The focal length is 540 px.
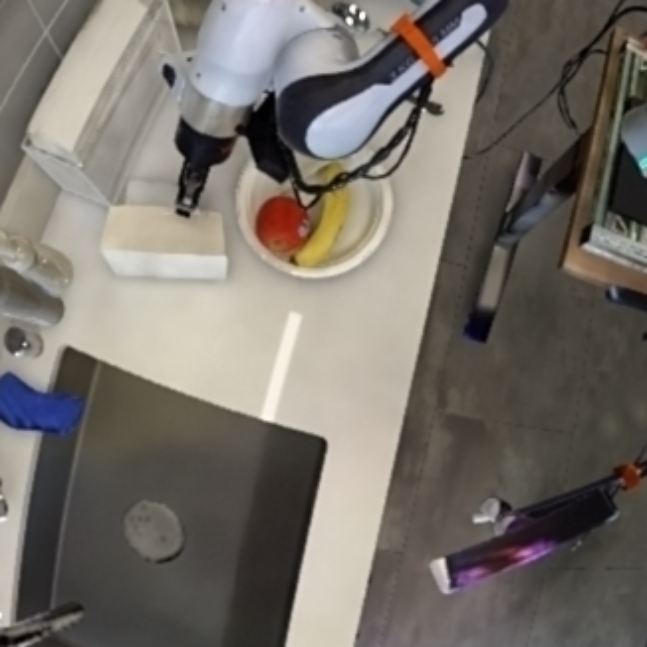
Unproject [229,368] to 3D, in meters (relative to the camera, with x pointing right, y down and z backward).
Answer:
(-0.131, 0.065, -0.755)

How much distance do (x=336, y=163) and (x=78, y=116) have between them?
372mm

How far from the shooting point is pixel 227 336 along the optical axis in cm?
76.0

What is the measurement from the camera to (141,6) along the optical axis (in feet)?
2.037

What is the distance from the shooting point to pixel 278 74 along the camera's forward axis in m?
0.494

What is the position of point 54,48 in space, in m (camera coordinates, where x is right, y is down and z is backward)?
(-0.395, -0.335, -0.628)

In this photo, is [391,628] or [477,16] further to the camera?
[391,628]

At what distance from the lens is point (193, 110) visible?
0.534 meters

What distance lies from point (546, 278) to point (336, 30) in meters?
1.386

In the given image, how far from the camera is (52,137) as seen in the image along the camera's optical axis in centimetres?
57.9

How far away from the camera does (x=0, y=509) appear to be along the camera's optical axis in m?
0.703

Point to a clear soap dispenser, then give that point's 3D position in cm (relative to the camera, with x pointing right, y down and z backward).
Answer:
(22,258), at (-38.6, -5.2, -62.8)

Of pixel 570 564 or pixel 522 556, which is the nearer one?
pixel 522 556

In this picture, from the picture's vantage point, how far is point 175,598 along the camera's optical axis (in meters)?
0.870

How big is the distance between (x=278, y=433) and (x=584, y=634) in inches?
55.19

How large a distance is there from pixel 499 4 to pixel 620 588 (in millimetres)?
1861

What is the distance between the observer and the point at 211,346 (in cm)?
75.8

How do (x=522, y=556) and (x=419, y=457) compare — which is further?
(x=419, y=457)
